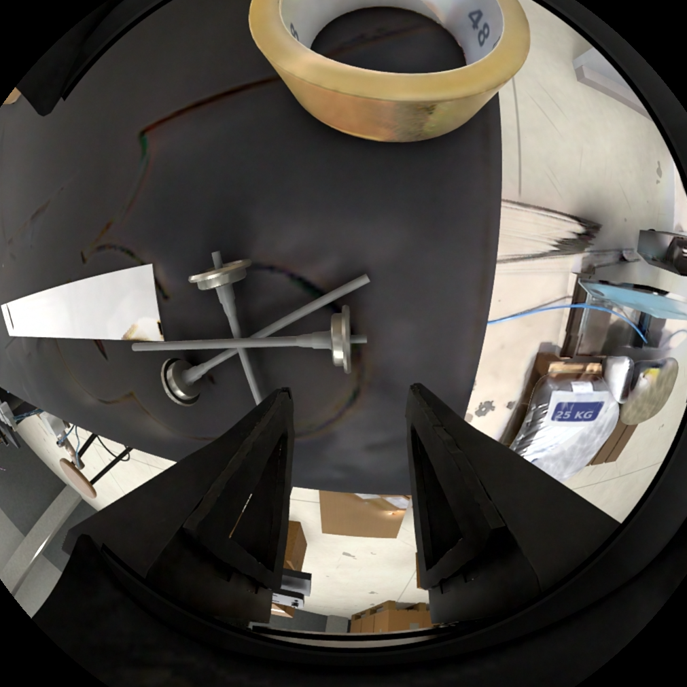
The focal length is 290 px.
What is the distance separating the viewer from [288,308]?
0.488 feet

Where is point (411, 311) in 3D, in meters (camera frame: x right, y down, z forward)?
(0.035, -0.016, 0.142)

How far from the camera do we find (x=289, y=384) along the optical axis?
0.168 meters

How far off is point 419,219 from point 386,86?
2.71 inches

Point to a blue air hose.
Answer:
(603, 309)

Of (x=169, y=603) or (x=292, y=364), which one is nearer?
(x=169, y=603)

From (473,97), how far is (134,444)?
1.146 feet

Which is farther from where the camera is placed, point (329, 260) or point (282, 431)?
point (329, 260)

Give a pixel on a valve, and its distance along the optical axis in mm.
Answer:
[340, 355], 124 mm

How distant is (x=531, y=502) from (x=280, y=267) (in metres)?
0.139

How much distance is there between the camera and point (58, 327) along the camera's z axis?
0.176 meters

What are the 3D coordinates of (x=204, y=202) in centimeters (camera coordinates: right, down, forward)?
(-7.5, -7.6, 12.8)

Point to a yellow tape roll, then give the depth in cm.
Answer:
(419, 101), 6.3 cm

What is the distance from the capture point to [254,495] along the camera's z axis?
78mm

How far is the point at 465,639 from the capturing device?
0.8 cm

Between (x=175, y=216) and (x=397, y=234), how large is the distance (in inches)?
4.83

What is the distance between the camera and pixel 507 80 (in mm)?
54

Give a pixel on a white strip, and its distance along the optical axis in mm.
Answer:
(92,309), 162 mm

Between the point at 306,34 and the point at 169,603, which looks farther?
the point at 306,34

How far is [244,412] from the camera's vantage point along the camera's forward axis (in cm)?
18.2

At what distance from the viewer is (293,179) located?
0.121 metres
